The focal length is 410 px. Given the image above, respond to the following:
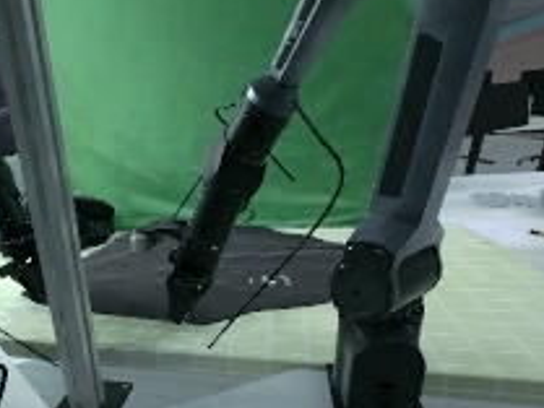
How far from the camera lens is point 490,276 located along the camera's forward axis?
0.814m

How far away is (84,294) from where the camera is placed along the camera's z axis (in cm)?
37.3

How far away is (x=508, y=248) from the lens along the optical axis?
3.206 feet

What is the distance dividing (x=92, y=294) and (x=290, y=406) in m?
0.419

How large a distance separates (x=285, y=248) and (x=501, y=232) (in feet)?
1.478

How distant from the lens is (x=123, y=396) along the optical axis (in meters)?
0.414

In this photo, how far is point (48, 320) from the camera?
57.8cm

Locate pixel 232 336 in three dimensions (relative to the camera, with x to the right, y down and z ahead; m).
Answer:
(-0.053, 0.182, 0.561)

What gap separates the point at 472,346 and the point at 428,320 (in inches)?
2.91

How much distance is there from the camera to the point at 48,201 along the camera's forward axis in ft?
1.094

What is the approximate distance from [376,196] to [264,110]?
144 mm

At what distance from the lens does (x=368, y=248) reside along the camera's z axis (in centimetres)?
39.7

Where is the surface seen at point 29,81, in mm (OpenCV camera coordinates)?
(-191, -99, 317)

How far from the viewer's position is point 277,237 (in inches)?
40.94

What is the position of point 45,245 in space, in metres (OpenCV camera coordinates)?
(-0.205, 0.032, 0.341)

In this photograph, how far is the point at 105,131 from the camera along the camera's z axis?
1151 millimetres

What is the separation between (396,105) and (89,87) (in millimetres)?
966

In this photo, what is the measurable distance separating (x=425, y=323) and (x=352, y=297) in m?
0.266
